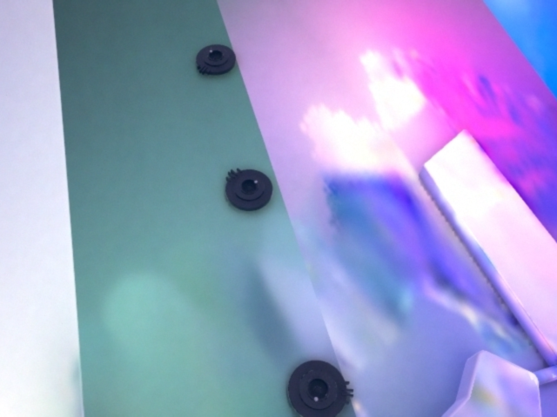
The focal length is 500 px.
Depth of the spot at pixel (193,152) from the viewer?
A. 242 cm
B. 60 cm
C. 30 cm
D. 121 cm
B. 60 cm
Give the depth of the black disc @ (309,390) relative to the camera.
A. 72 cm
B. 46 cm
B. 46 cm
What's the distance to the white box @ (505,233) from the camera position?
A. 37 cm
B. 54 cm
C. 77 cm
B. 54 cm
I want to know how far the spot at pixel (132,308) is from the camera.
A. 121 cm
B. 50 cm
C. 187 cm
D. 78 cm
B. 50 cm
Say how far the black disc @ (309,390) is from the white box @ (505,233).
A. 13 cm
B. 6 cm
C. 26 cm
C. 26 cm
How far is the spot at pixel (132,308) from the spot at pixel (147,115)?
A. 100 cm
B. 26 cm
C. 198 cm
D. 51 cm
B. 26 cm
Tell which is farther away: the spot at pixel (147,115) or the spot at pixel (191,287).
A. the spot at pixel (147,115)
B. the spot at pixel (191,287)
A. the spot at pixel (147,115)
